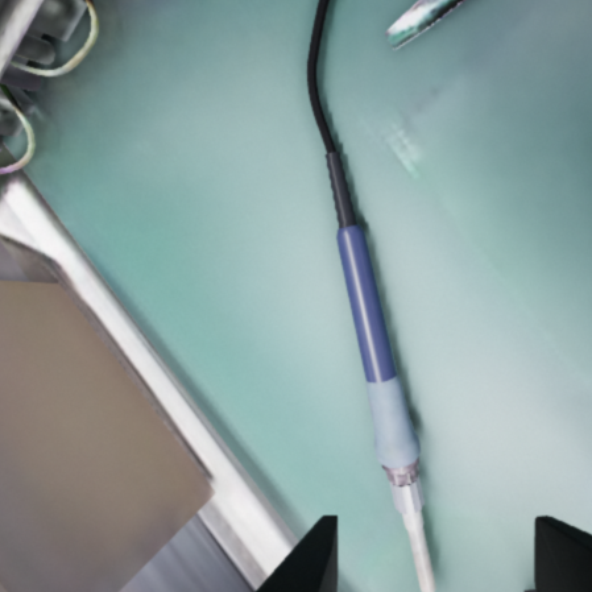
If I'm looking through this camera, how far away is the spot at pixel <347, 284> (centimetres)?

18.2 centimetres.

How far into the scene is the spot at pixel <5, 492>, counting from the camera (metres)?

0.210 metres.

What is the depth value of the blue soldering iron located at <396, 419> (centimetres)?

18.5 centimetres.

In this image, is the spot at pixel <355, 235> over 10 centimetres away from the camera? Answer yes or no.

Yes.

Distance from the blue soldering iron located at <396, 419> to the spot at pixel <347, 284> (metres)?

0.070 metres.

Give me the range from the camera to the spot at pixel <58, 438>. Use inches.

9.1 inches.

